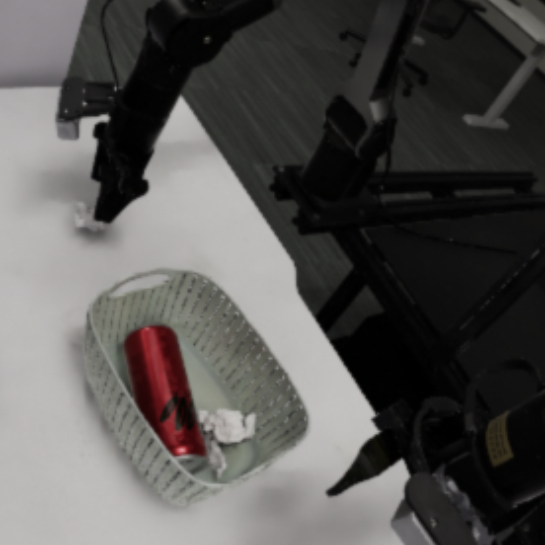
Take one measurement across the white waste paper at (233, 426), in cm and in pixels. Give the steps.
Actual size ~ 4.8 cm
Edges: (203, 426), (254, 426)
Size in the image = 254 - 203 = 51 px
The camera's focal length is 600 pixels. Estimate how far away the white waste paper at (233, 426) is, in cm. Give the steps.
Distance = focal length * actual size / size in the image = 600 * 4.8 / 51 = 56.5 cm
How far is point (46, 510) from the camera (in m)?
0.468
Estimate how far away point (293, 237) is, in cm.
207.5
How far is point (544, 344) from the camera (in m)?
0.968
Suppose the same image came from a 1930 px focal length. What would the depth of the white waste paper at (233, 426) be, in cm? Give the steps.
Distance = focal length * actual size / size in the image = 1930 * 4.8 / 51 = 181.6 cm
